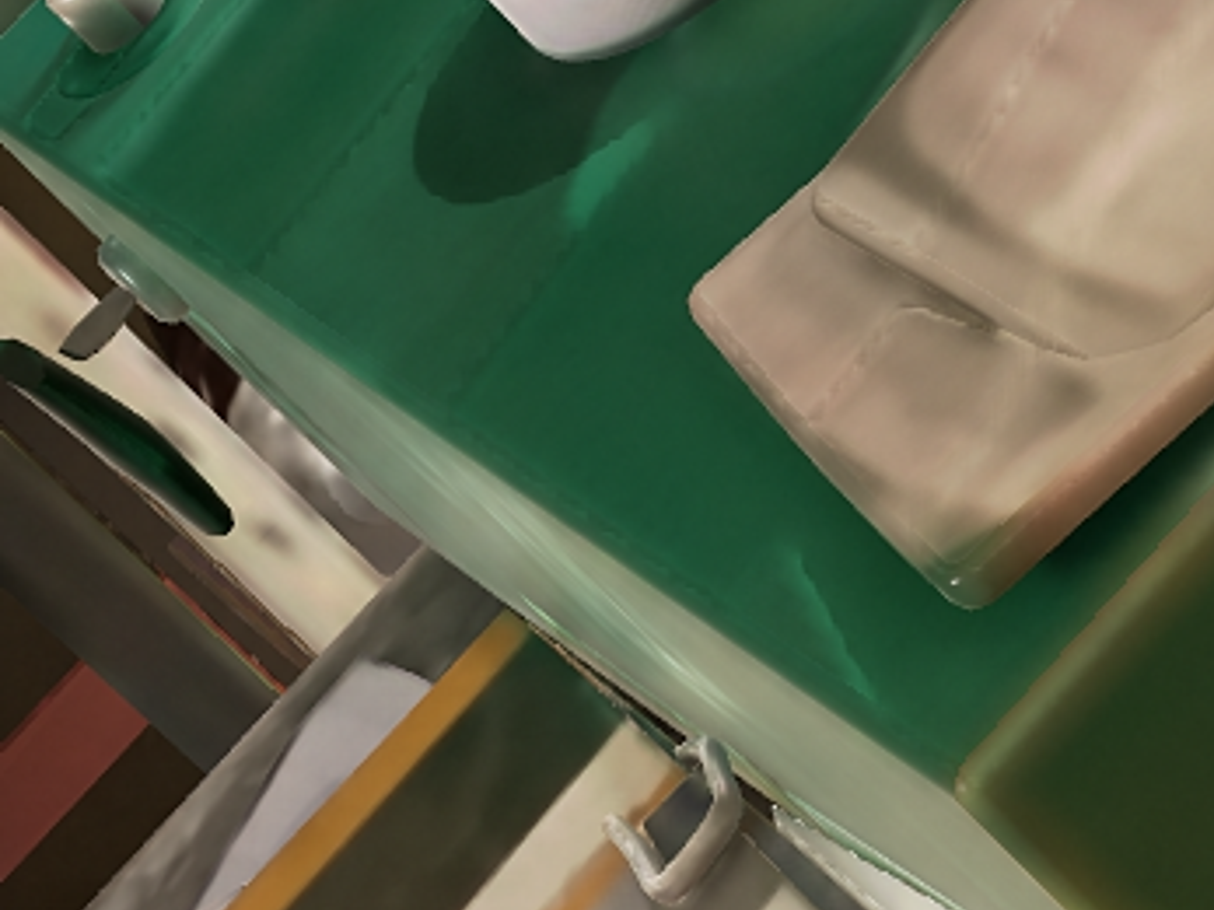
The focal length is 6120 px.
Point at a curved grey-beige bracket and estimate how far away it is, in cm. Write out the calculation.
Pixel: (701, 838)
Endpoints: (633, 867), (731, 774)
Span in pixels = sqrt((731 - 633)^2 + (867 - 774)^2) = 135 px
Real span ≈ 2.0 cm
Depth = focal length * real span / span in pixels = 6120 * 2.0 / 135 = 90.7 cm
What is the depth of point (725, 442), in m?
0.81
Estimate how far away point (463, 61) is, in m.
0.93
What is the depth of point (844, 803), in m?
0.86
